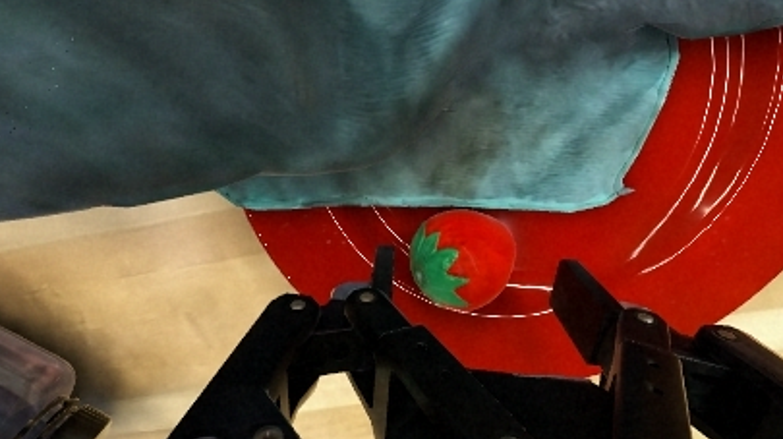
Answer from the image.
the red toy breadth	4.3 cm
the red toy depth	16.0 cm
